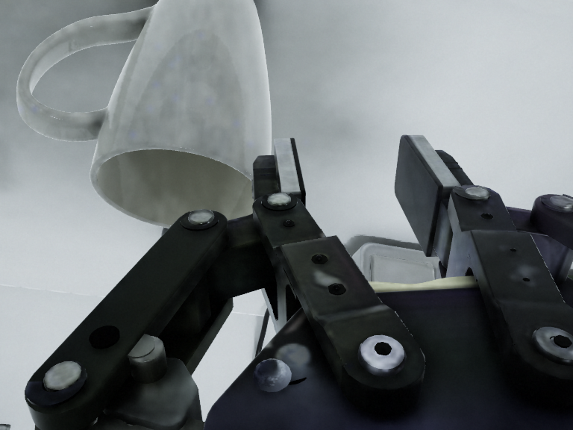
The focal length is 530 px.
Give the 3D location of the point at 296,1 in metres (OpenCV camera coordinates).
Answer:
(0.005, -0.102, 0.254)

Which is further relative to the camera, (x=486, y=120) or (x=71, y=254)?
(x=71, y=254)

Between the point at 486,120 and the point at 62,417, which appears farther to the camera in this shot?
the point at 486,120

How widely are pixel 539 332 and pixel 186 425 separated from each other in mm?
55

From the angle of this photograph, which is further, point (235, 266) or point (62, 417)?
point (235, 266)

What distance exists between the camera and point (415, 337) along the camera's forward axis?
87mm

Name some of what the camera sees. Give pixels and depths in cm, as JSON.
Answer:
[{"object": "plain white mug", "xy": [209, 58], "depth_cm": 20.6}]

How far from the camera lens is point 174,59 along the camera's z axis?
203 mm

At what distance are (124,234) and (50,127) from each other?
1.059 feet

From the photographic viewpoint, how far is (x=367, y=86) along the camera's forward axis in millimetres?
305

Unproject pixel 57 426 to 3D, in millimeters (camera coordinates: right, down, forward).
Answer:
(-33, 31, 78)

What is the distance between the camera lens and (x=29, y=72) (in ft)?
0.667

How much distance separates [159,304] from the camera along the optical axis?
95 mm

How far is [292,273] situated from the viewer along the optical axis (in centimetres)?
9.6

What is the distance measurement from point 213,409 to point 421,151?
0.340 ft

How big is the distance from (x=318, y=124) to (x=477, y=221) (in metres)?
0.231

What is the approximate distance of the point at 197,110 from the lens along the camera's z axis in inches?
7.57

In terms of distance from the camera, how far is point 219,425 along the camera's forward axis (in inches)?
2.88
